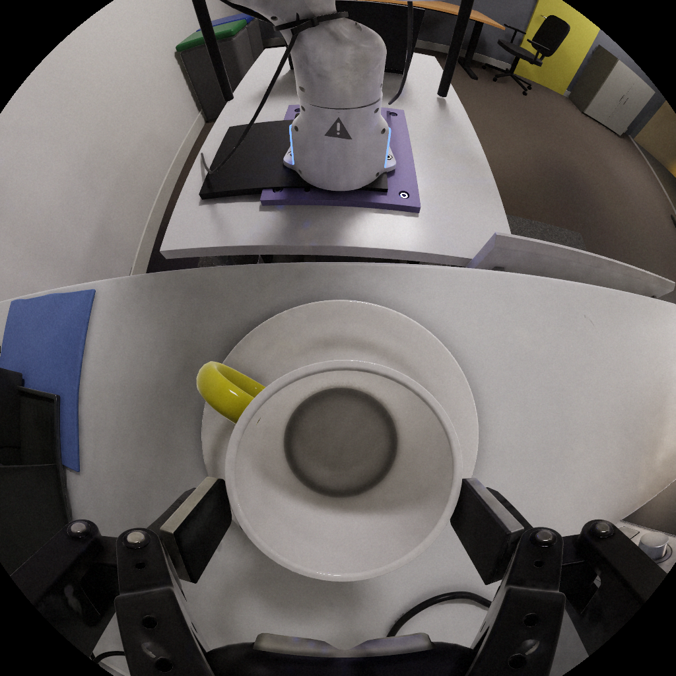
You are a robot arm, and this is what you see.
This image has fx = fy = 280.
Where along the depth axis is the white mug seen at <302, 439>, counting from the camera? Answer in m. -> About 0.172 m.
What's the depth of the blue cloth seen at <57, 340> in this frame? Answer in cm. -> About 19.8 cm.
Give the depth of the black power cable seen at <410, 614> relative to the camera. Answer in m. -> About 0.139 m.
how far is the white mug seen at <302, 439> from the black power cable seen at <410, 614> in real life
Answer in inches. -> About 7.0 in.
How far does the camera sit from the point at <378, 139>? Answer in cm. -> About 32.2 cm.
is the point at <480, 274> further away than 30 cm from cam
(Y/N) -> N.
